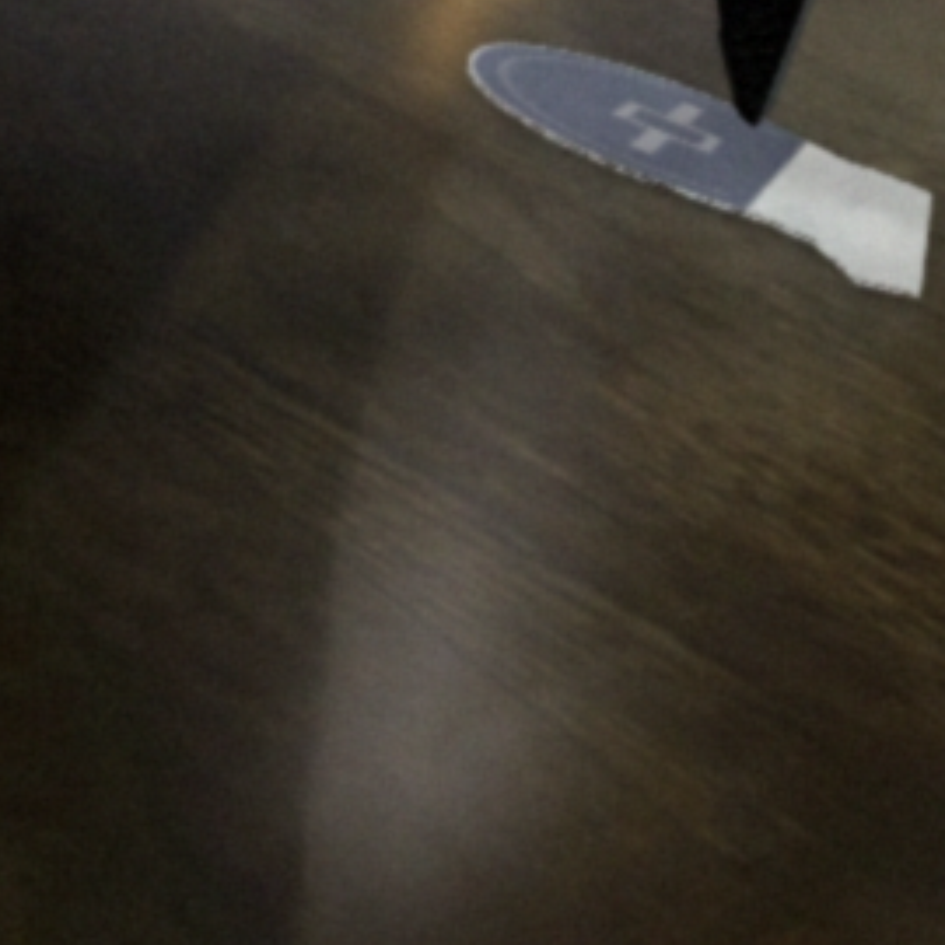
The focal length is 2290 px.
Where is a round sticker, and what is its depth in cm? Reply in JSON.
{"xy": [561, 85], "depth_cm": 59.9}
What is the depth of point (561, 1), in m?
0.705
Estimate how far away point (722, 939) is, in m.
0.267
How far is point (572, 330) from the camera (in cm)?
43.9
